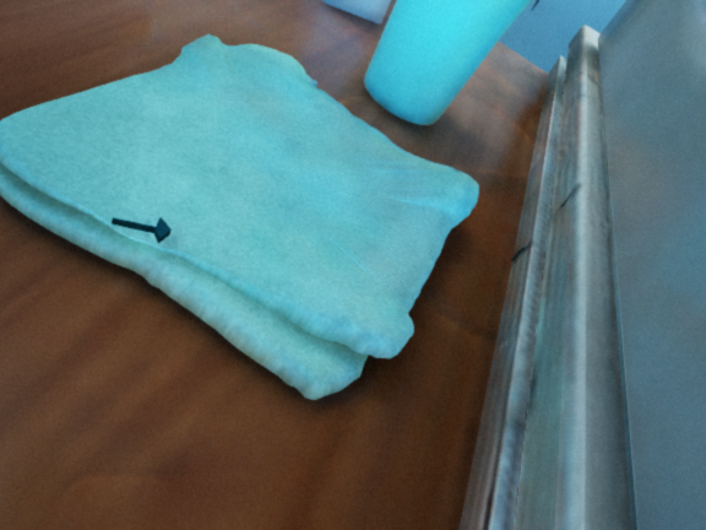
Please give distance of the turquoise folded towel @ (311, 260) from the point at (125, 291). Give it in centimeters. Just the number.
4.4

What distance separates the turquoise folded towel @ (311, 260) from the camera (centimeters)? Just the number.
14.4

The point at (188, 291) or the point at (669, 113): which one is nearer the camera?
point at (188, 291)

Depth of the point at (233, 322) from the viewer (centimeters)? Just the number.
12.7

